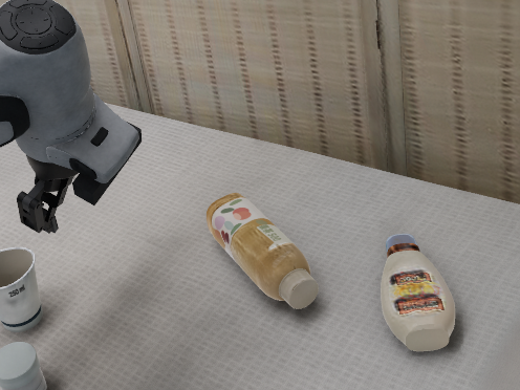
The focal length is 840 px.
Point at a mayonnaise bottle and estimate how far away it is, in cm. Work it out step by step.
Location: (417, 294)
Edge pixels: (380, 297), (452, 297)
Apparent size = 452 − 380 = 72 px
Actual size ≈ 7.4 cm
Depth = focal length × actual size / apparent size = 840 × 7.4 / 72 = 86.3 cm
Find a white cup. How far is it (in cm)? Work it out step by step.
Location: (19, 299)
Edge pixels: (1, 249), (12, 331)
Apparent size = √((12 − 1)² + (331 − 249)²) = 83 px
Actual size ≈ 9.9 cm
Depth = focal length × actual size / apparent size = 840 × 9.9 / 83 = 100.2 cm
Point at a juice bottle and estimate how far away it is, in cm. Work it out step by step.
Location: (264, 257)
Edge pixels: (237, 263), (275, 225)
Apparent size = √((275 − 237)² + (263 − 225)²) = 54 px
Actual size ≈ 6.6 cm
Depth = focal length × actual size / apparent size = 840 × 6.6 / 54 = 102.7 cm
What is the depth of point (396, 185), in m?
1.121
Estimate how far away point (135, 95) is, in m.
1.571
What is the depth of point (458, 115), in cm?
124.1
